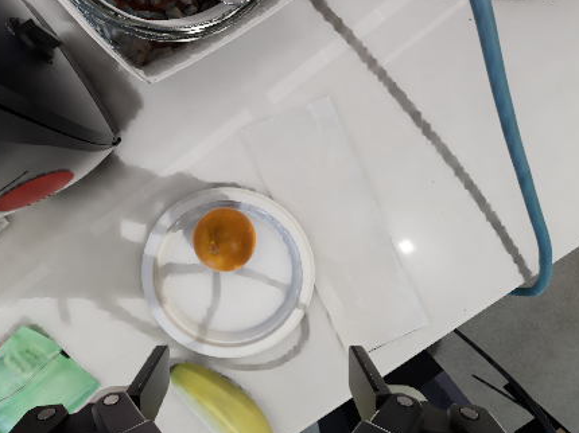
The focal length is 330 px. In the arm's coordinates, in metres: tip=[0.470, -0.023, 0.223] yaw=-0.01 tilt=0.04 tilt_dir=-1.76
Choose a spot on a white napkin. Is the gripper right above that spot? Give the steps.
White napkin: pixel (288, 143)
Going straight down, the gripper lands at: (261, 271)
Offset right in the picture ≈ 0.023 m
Offset up in the picture ≈ 0.115 m
Picture right, in the arm's axes = (cos(yaw), sin(yaw)) = (cos(-0.01), sin(-0.01)) = (1.000, -0.010)
Picture up, in the arm's axes = (-sin(yaw), cos(yaw)) = (0.010, 1.000)
Move = offset right × picture right + offset up × picture up = 0.023 × (1.000, -0.010) + 0.115 × (0.010, 1.000) = (0.024, 0.115) m
New position = tip + move = (0.470, -0.023) + (0.024, 0.115) = (0.494, 0.092) m
Length of the move = √(0.024² + 0.115²) = 0.117 m
Lined up (within 0.02 m)? 0.117 ≥ 0.02, so no
